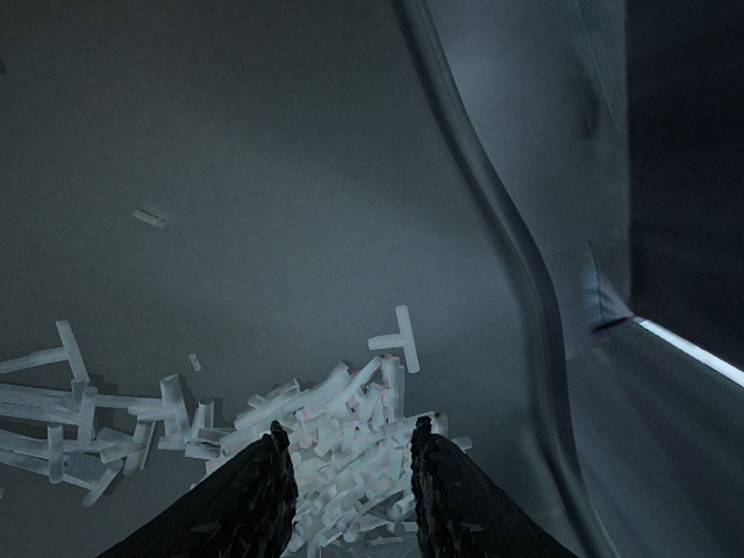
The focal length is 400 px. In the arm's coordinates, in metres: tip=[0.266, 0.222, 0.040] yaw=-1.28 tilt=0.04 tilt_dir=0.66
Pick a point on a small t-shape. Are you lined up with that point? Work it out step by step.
Small t-shape: at (408, 342)
Going straight down, the gripper lands at: (361, 373)
Offset right in the image ≈ 0.011 m
Offset up in the image ≈ 0.007 m
Image right, in the arm's axes = (cos(yaw), sin(yaw)) = (cos(-1.28), sin(-1.28)) = (0.287, -0.958)
Image up, in the arm's axes = (-sin(yaw), cos(yaw)) = (0.958, 0.287)
Move = offset right · image right + offset up · image up = 0.011 · (0.287, -0.958) + 0.007 · (0.958, 0.287) = (0.010, -0.009) m
New position = tip + move = (0.266, 0.222) + (0.010, -0.009) = (0.276, 0.213) m
Distance to move = √(0.010² + (-0.009)²) = 0.013 m
Lined up (within 0.02 m)? 0.013 < 0.02, so yes
